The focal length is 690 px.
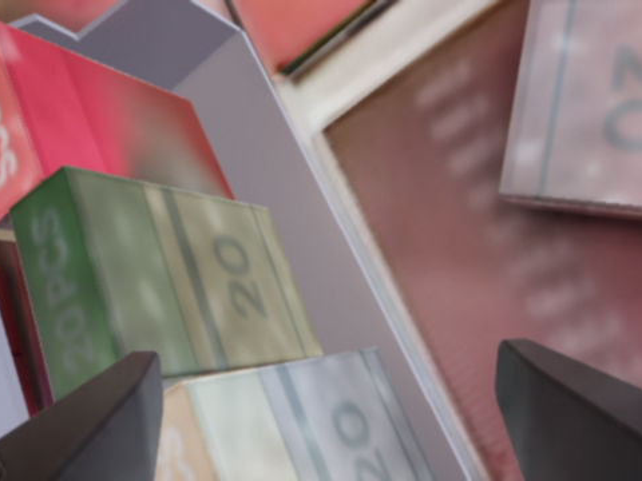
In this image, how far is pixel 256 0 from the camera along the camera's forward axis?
0.257 metres

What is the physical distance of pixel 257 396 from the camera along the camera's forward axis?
164 mm

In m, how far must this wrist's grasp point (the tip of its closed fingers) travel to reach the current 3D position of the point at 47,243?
0.084

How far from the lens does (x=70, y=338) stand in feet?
0.499

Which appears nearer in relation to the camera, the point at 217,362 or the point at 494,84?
the point at 217,362

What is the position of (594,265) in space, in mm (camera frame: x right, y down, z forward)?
(76, 7, 194)

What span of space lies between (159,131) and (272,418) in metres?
0.106

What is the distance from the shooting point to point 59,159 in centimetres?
17.1

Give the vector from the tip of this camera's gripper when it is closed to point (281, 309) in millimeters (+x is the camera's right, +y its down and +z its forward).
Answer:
(-13, -1, 97)

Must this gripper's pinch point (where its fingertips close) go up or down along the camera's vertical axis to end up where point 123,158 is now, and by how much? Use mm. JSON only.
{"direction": "up", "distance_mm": 46}

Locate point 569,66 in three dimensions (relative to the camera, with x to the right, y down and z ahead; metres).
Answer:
(0.063, -0.045, 0.180)

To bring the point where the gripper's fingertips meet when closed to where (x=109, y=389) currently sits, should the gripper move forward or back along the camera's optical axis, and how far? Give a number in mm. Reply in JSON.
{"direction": "back", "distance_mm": 22}

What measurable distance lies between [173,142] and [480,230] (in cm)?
10.3

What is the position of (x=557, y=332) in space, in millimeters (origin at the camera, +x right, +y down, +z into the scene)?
(66, 26, 198)

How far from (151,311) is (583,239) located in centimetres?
12.0

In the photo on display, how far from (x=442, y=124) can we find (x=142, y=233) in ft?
0.338

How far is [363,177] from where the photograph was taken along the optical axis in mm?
232

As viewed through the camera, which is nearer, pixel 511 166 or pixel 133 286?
pixel 133 286

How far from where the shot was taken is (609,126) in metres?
0.174

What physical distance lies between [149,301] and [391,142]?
0.104 metres

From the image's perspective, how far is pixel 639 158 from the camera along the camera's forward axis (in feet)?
0.557

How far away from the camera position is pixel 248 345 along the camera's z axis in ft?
0.607

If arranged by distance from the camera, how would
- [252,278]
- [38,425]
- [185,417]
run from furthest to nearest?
[252,278], [185,417], [38,425]

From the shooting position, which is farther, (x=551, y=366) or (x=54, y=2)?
(x=54, y=2)

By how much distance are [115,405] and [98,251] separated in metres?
0.077

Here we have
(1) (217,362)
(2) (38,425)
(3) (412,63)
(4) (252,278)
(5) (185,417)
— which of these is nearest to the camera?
(2) (38,425)

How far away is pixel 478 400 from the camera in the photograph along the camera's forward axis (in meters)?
0.206
